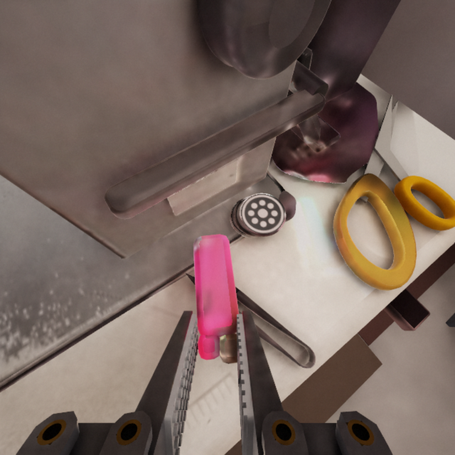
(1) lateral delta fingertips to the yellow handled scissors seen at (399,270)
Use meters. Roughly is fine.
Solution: 0.13 to the right
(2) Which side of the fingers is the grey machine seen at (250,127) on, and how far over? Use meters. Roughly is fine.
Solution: 0.02 to the right
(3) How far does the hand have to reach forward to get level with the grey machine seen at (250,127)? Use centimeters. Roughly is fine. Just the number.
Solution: 2
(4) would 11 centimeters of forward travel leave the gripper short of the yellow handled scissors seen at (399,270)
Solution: No.
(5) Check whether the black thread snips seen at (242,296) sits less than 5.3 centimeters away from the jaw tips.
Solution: Yes.
